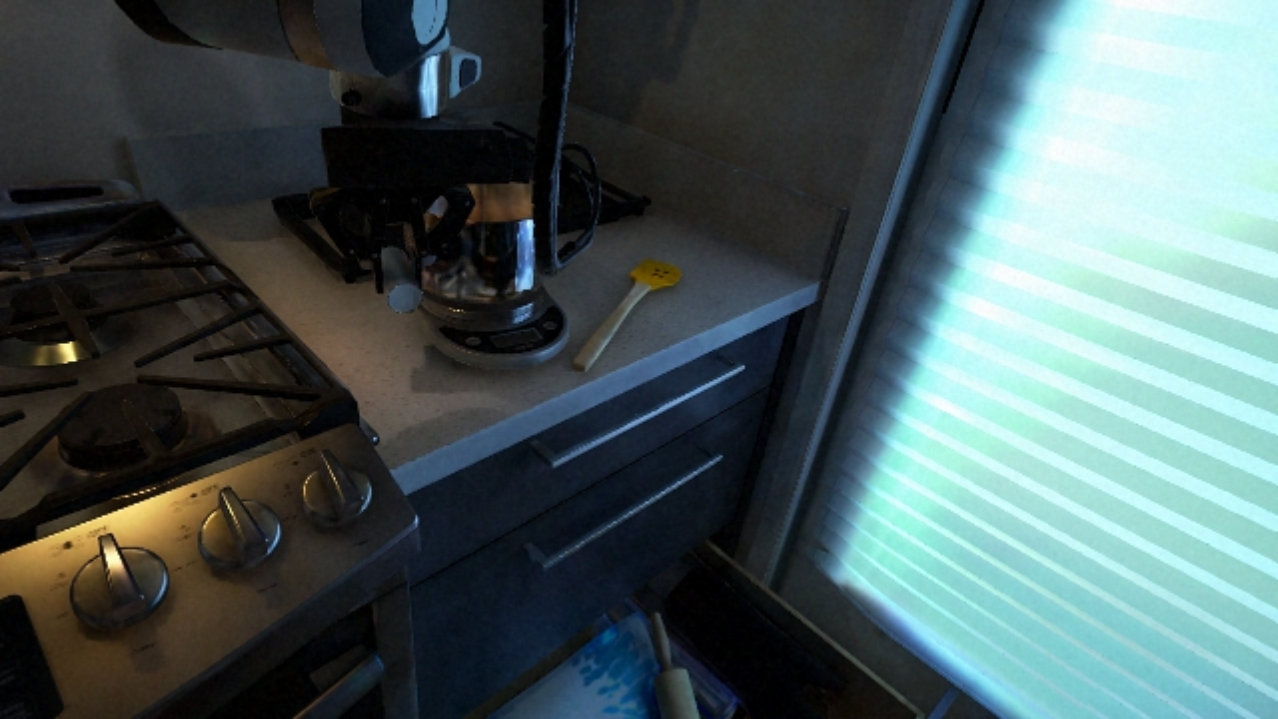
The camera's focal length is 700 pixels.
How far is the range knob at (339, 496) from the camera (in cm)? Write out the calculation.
Physical size ≈ 5.2 cm
Edge pixels: (305, 477), (365, 512)
Apparent size = sqrt((365 - 305)^2 + (512 - 477)^2) = 69 px
Distance = focal length * physical size / apparent size = 700 * 5.2 / 69 = 52.8 cm
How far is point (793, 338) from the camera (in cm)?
112.3
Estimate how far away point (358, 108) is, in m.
0.516
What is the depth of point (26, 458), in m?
0.500
